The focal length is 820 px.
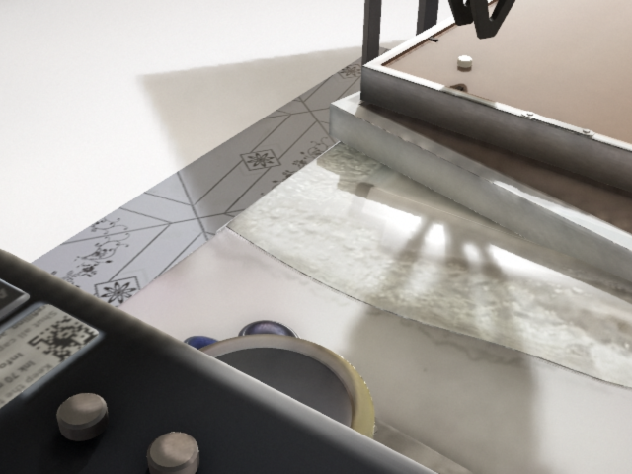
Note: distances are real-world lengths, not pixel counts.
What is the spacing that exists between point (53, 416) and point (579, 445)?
0.956 ft

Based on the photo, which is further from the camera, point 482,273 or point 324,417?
point 482,273

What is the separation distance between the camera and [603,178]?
550 millimetres

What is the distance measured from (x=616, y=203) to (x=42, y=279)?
0.407 meters

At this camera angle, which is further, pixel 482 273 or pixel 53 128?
pixel 53 128

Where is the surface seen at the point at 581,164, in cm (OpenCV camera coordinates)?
(18.1, -5.0, 55.6)

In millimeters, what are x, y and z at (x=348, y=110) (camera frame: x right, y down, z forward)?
(25, -98, 636)

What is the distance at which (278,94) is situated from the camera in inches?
101.48

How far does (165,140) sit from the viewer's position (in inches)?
91.58

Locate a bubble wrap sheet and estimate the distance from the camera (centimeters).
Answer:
(354, 203), 57.6 centimeters

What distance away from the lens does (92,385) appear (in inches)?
8.29

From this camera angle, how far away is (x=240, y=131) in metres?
2.374

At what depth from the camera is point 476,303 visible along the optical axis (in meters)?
0.492

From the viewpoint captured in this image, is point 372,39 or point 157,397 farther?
point 372,39

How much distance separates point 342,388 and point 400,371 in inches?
4.47

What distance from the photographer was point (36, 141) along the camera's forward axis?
7.585 feet

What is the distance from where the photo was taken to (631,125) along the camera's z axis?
56.5cm

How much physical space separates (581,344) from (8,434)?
349 mm
